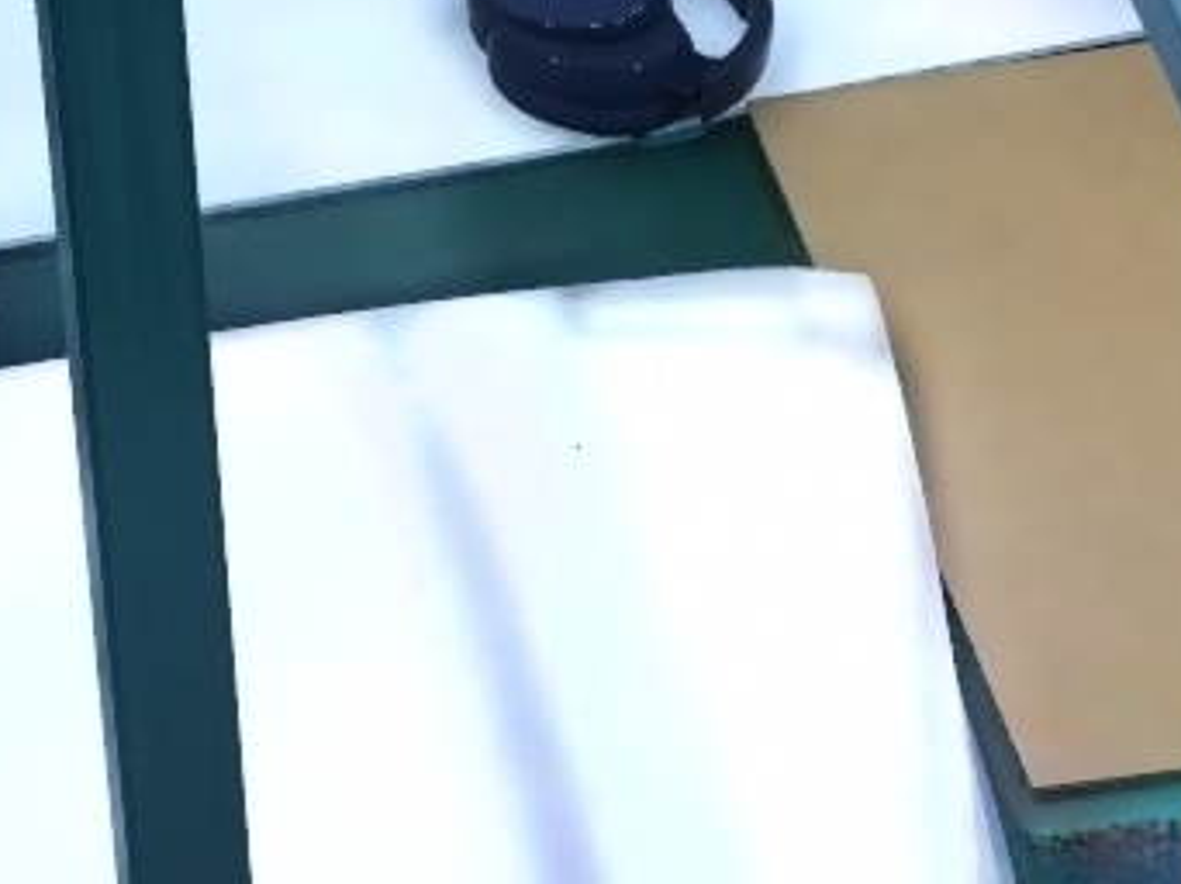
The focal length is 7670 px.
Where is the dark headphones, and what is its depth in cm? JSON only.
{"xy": [616, 77], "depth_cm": 355.9}
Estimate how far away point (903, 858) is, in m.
3.191
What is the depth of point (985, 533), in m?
3.368
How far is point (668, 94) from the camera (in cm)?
356.6
